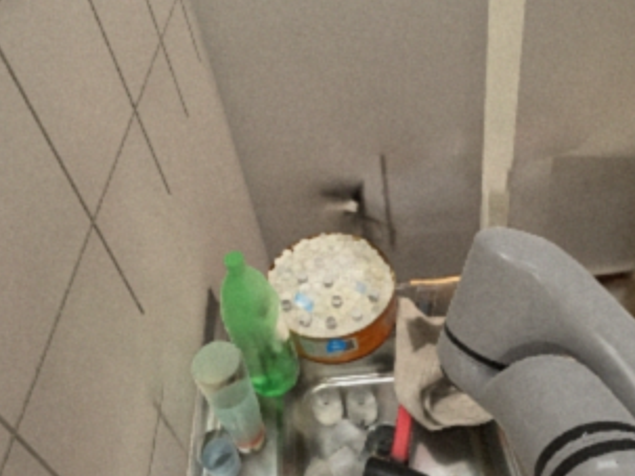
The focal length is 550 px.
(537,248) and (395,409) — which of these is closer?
(537,248)

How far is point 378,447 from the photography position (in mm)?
986

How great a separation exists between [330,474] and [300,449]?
0.064 m

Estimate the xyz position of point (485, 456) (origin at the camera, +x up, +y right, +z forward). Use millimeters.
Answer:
(-345, 260, 960)

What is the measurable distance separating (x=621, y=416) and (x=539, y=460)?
0.043 m

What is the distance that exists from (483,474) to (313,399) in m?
0.288

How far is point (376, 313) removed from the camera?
959mm

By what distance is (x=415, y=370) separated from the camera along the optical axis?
92.7cm

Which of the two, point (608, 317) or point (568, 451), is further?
point (608, 317)

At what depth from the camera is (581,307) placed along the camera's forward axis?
1.148 ft

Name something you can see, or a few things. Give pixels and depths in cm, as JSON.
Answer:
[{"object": "green plastic bottle", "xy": [254, 298], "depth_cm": 79.5}, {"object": "black rubber mallet", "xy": [376, 474], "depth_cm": 90.2}, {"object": "orange tub", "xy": [344, 347], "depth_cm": 94.1}, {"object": "translucent bottle", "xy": [225, 382], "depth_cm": 73.4}, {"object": "blue plastic cup", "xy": [214, 449], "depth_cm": 87.6}]

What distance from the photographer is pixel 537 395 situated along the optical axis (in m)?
0.308

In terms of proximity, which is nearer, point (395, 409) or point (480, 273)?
point (480, 273)

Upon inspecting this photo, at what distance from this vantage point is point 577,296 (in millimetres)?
351

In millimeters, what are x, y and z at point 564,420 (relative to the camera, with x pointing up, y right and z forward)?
(-85, 114, 288)

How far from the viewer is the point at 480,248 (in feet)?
1.221

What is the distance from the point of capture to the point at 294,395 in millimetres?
1057

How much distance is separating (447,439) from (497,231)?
69.9 cm
